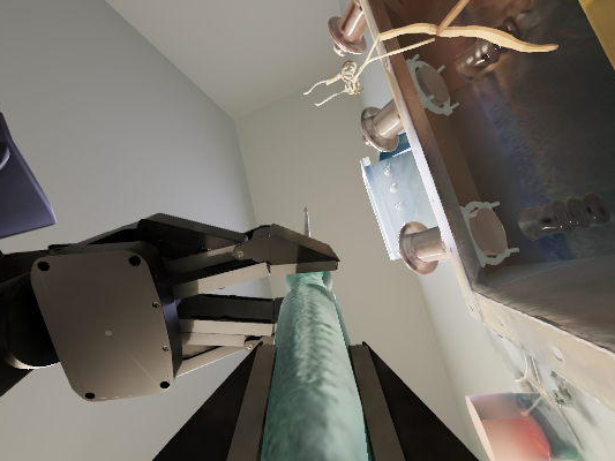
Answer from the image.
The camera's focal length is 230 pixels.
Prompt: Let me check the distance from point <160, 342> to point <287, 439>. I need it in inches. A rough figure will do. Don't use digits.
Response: Four inches.

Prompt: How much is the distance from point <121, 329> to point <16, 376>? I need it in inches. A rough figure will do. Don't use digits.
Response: Two inches.

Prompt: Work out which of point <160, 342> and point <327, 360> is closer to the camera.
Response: Point <327, 360>.

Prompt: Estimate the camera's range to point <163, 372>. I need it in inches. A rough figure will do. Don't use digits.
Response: Four inches.

